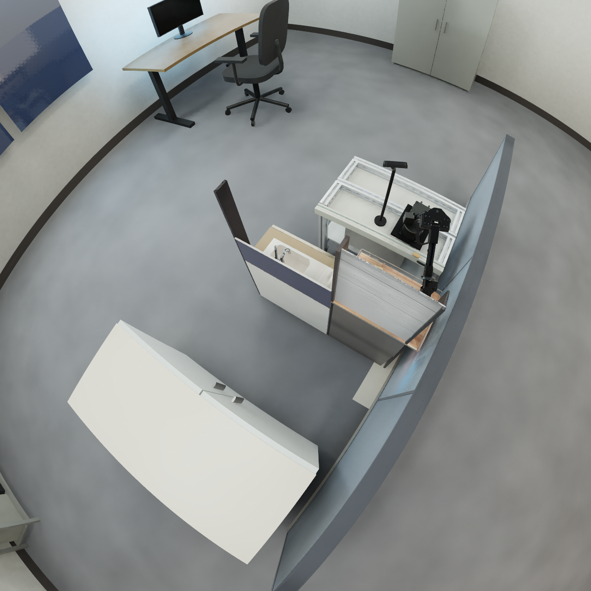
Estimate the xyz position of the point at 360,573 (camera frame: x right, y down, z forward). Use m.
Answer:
(0.352, 1.498, 1.145)

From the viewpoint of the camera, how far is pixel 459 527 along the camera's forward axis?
3.894 feet

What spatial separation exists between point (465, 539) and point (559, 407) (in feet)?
3.325

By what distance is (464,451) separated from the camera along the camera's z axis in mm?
1359

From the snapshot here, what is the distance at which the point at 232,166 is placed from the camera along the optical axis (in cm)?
220.5

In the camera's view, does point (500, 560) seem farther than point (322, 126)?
No

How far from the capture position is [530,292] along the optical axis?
5.457 feet

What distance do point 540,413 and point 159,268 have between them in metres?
2.647

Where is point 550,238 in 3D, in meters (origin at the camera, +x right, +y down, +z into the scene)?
(2.014, -0.451, 1.808)

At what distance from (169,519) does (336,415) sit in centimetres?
114.5

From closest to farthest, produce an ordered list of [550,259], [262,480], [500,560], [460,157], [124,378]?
1. [262,480]
2. [124,378]
3. [500,560]
4. [550,259]
5. [460,157]

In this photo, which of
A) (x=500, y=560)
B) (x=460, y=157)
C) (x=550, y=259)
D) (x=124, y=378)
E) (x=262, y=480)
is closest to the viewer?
(x=262, y=480)

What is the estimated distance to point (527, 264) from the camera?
174.2cm

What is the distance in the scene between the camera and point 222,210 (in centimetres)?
104.2

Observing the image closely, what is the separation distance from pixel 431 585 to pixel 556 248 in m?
2.490

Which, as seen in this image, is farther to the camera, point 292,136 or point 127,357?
point 292,136

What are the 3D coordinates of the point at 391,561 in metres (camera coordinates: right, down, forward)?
(0.520, 1.436, 1.158)

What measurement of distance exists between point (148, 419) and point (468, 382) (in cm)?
159.6

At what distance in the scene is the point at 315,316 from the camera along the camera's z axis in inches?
58.64

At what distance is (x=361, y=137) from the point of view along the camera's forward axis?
2.252 metres

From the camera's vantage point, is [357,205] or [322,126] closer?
[357,205]

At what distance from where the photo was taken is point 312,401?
1540mm

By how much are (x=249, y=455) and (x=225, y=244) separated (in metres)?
1.408
